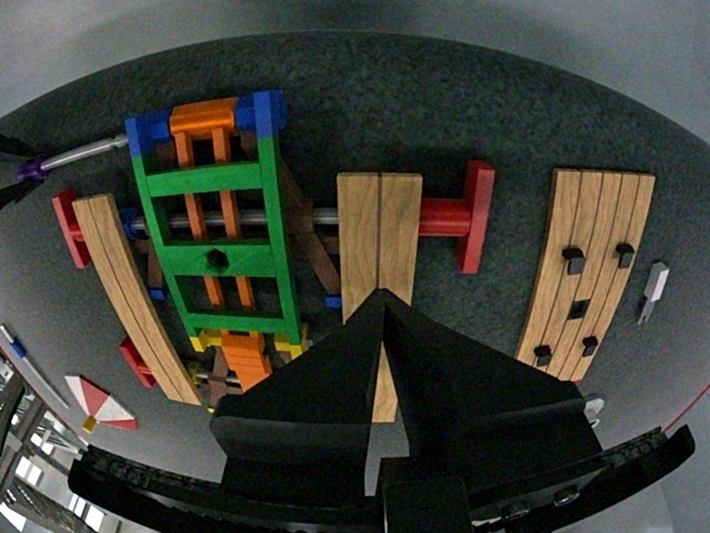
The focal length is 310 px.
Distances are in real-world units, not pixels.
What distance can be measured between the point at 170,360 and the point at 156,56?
0.18 metres

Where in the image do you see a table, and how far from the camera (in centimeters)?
[616,207], 12.6 centimeters

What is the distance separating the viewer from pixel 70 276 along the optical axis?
6.81 inches

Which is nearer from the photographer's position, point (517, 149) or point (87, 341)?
point (517, 149)

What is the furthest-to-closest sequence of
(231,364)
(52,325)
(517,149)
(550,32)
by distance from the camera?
(550,32) > (52,325) > (231,364) > (517,149)

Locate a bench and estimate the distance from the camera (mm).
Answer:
[148, 343], 168 mm

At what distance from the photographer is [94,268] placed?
0.548 feet

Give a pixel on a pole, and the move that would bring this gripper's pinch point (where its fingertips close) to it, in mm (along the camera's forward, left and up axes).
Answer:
(12, 339), offset (104, 468, -85)

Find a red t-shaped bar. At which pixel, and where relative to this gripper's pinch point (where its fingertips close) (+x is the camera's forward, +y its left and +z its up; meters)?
(452, 213), offset (0.000, -0.030, 0.035)

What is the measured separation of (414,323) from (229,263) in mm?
87

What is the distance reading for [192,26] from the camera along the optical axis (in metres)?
0.66

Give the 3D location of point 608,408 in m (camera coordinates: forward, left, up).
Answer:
(0.249, -0.287, -0.161)

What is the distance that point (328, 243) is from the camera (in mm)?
139

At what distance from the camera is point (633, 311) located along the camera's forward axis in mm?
170

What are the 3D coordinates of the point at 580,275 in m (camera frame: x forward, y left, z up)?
(0.149, -0.130, -0.005)

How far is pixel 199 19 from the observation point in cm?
65.0

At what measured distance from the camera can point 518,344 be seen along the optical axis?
0.18 m

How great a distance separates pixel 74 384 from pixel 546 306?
0.48 metres

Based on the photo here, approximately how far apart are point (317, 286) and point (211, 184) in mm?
78

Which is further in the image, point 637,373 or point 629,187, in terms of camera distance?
point 637,373

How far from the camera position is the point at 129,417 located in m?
0.28

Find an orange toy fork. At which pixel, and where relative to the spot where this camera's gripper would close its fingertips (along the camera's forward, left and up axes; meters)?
(220, 125), offset (-0.019, 0.063, 0.068)

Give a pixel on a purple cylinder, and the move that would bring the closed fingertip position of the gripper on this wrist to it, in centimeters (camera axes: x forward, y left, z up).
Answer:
(25, 172), offset (-1.8, 20.9, 6.9)
